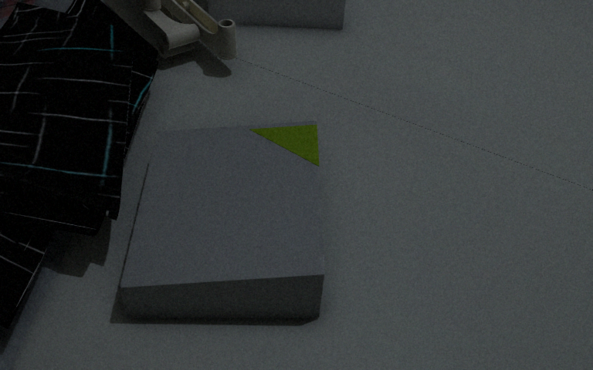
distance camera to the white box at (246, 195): 0.417 m
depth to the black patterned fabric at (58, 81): 0.504 m
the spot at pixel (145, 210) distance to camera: 0.412 m
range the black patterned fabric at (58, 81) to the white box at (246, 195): 0.197 m
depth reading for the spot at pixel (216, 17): 0.644 m
